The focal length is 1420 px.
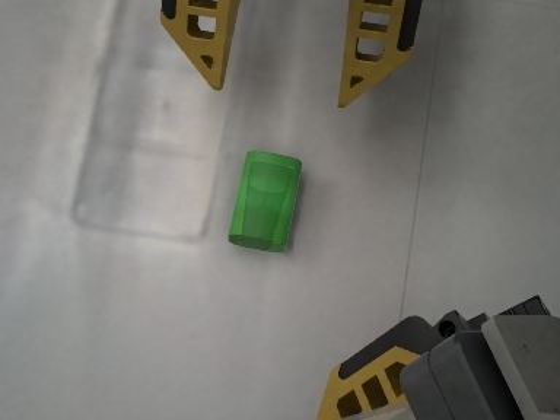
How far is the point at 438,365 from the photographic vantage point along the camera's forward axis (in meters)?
0.401

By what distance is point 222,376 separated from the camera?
56.0cm

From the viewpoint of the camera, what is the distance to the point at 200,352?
56.4cm

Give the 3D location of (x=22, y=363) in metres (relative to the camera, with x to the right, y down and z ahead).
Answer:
(-0.101, 0.061, 0.560)

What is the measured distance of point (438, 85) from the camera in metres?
0.616

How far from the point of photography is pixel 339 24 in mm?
627

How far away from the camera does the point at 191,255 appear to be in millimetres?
581

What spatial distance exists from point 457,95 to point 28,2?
19.3 cm

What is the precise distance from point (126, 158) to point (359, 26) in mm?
123

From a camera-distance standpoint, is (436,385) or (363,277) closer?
(436,385)

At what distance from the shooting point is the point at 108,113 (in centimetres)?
60.6

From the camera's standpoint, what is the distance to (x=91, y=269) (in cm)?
57.7

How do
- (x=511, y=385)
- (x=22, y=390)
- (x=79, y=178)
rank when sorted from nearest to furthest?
(x=511, y=385) → (x=22, y=390) → (x=79, y=178)

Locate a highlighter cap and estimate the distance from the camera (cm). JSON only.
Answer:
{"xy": [271, 181], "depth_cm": 57.8}

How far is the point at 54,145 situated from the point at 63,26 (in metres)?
0.058

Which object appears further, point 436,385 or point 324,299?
point 324,299

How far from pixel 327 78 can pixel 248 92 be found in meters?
0.035

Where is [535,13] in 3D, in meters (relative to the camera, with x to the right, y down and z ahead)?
(0.113, -0.087, 0.632)
